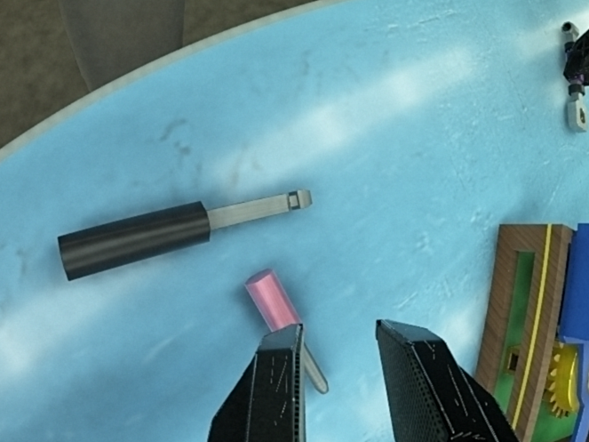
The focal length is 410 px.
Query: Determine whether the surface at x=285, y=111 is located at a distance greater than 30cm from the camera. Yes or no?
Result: no
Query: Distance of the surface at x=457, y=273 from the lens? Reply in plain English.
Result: Estimated at 19.7cm.
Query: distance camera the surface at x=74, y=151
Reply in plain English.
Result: Approximately 12.6cm.
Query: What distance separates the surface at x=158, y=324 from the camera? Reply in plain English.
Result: Roughly 13.7cm.
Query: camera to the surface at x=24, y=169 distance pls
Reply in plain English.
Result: About 11.9cm from the camera.
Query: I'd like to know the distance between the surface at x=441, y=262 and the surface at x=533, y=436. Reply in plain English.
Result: Best guess: 15.1cm.
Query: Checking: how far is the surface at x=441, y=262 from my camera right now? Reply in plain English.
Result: Depth: 19.2cm.
